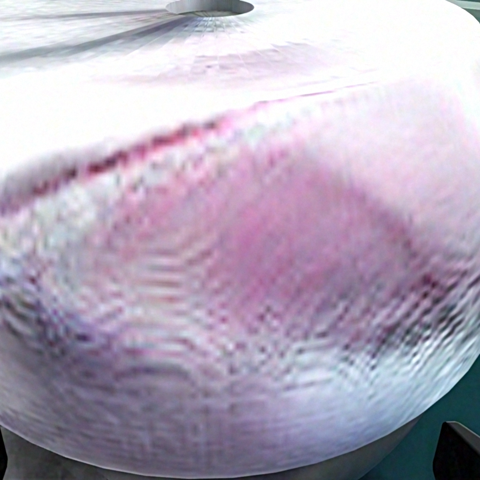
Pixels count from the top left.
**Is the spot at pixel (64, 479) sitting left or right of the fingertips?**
left

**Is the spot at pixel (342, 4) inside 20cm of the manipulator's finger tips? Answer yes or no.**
yes

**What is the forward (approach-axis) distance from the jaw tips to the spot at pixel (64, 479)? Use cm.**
1.0cm

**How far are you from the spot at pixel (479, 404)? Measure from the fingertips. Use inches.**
3.3in

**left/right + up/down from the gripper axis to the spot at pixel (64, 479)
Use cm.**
left 4.1cm, then down 2.3cm

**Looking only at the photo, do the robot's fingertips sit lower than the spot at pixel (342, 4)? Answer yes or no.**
yes

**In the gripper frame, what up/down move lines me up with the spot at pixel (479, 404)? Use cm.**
down 2.1cm

